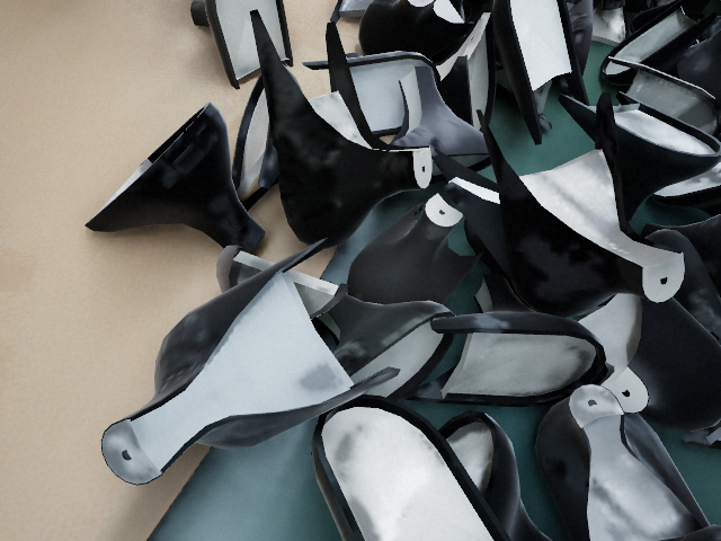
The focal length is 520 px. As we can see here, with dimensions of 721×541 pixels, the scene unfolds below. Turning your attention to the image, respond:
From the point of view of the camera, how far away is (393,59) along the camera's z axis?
238 mm

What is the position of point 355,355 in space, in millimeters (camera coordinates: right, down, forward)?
(-2, 26, 160)

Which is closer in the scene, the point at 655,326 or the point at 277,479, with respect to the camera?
the point at 277,479

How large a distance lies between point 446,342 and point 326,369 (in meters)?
0.068

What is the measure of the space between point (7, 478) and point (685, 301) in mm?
253

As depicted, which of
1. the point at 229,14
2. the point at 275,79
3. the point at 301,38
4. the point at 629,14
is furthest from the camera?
the point at 629,14

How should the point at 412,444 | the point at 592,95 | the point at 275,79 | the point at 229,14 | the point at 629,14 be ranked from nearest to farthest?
the point at 412,444, the point at 275,79, the point at 229,14, the point at 592,95, the point at 629,14

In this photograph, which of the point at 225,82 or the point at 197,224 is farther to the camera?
the point at 225,82

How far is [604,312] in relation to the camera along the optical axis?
0.219m

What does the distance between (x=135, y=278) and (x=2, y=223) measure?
5.2 cm

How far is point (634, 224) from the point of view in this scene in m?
0.285

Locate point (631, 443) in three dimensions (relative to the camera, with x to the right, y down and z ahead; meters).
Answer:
(0.087, 0.055, 0.167)

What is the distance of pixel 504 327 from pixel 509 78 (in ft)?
0.497

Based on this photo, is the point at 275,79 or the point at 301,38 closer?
the point at 275,79

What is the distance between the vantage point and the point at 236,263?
15.1 cm

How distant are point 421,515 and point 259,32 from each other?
0.157 metres

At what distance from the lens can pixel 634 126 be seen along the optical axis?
0.265m

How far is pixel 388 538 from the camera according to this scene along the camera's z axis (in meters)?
0.126

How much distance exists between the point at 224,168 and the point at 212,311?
57 mm

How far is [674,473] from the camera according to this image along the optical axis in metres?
0.167

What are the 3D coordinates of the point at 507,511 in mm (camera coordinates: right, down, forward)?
(42, 68, 147)

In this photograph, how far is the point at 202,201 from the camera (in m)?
0.179

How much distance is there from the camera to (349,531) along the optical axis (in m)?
0.121
